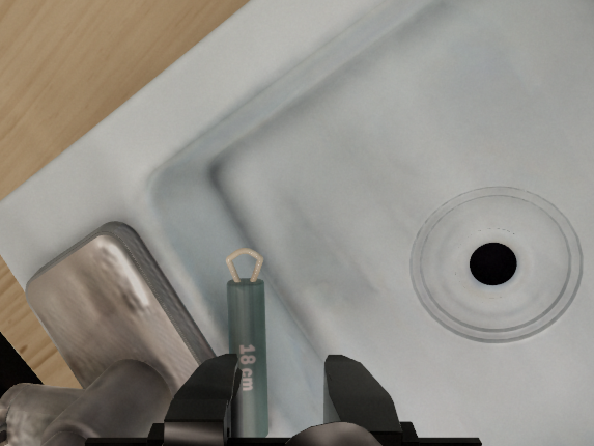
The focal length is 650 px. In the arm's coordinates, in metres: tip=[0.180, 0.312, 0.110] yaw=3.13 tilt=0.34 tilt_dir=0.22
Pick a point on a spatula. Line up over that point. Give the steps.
Spatula: pixel (254, 409)
Going straight down, the gripper lands at: (348, 292)
Offset right in the picture ≈ -0.018 m
Offset up in the picture ≈ -0.022 m
Picture right, in the arm's axes = (cos(yaw), sin(yaw)) = (cos(3.13), sin(3.13)) = (-1.000, 0.012)
Picture up, in the arm's axes = (-sin(yaw), cos(yaw)) = (-0.012, -1.000)
Move = offset right × picture right + offset up × picture up = -0.018 × (-1.000, 0.012) + (-0.022) × (-0.012, -1.000) = (0.018, 0.022) m
Target = tip + move = (0.180, 0.312) + (0.018, 0.022) = (0.198, 0.334) m
Length of the move = √(0.018² + 0.022²) = 0.028 m
Lined up before moving (within 0.02 m)? 0.028 ≥ 0.02, so no
